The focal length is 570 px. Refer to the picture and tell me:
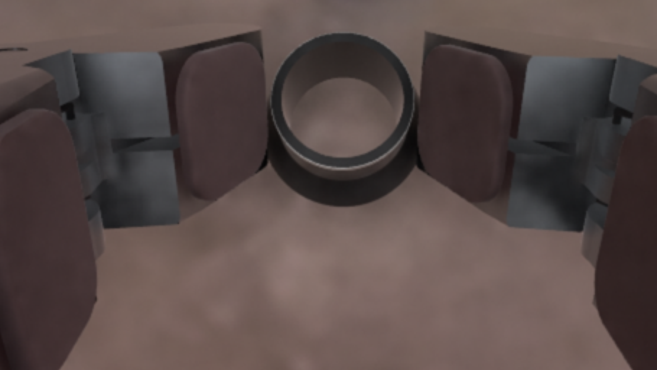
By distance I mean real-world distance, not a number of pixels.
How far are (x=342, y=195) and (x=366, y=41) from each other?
39mm

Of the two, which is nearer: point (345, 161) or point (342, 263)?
point (345, 161)

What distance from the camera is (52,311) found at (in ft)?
0.222

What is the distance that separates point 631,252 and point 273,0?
0.160 meters

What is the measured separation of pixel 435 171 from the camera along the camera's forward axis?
129 mm

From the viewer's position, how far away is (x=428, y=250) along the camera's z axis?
0.193 m

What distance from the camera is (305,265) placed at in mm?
193

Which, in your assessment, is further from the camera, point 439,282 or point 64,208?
point 439,282

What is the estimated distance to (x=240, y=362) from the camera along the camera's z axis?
0.622 feet

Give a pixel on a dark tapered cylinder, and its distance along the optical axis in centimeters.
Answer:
(338, 175), 14.1 centimeters

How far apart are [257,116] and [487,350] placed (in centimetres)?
11.5

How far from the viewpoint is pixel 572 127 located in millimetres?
102

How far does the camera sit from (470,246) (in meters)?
0.192

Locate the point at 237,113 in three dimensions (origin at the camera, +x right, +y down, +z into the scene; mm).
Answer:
(-19, -15, 122)

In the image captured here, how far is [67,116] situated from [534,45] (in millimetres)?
86

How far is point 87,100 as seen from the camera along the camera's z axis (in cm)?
10.1

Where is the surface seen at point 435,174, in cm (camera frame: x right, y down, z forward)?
(2.4, -0.2, 12.9)

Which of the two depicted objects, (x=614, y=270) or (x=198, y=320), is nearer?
(x=614, y=270)
